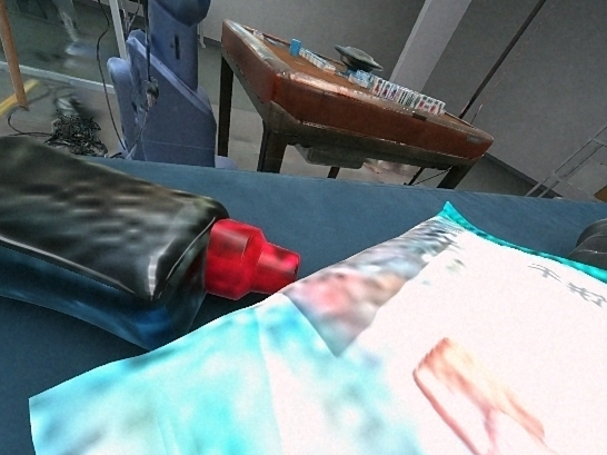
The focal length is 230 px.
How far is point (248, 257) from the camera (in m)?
0.075
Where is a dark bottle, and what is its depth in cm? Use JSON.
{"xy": [15, 217], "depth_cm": 5.5}
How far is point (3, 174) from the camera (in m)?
0.063
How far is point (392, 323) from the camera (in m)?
0.055
